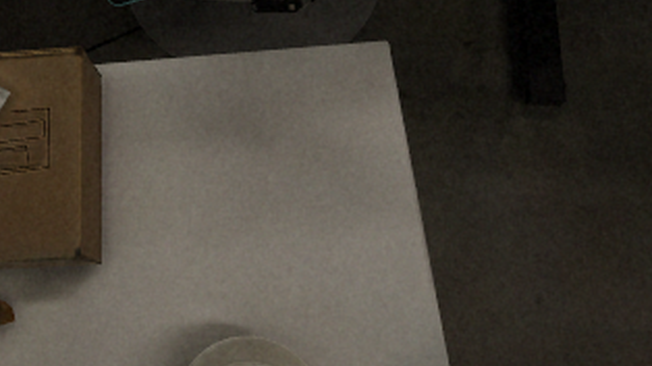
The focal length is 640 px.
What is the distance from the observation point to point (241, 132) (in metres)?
0.61

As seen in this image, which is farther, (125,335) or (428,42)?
(428,42)

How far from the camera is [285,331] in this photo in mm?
581

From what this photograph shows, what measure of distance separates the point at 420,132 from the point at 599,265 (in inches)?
16.14

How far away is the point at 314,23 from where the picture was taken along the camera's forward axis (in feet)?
4.59

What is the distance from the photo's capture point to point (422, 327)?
1.956 ft

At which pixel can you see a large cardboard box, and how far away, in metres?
(48,215), 0.494 metres

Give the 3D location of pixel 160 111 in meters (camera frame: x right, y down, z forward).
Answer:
(-0.161, -0.069, 0.601)

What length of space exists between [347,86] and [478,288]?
2.729 ft

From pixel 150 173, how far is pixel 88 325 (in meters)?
0.14

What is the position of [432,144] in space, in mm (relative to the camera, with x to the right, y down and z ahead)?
(211, -88, 1406)

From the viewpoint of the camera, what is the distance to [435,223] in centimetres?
137.7

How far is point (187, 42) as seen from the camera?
4.464 ft

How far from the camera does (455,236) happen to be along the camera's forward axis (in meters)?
1.38

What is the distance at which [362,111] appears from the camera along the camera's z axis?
0.62 metres

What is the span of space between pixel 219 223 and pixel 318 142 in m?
0.12
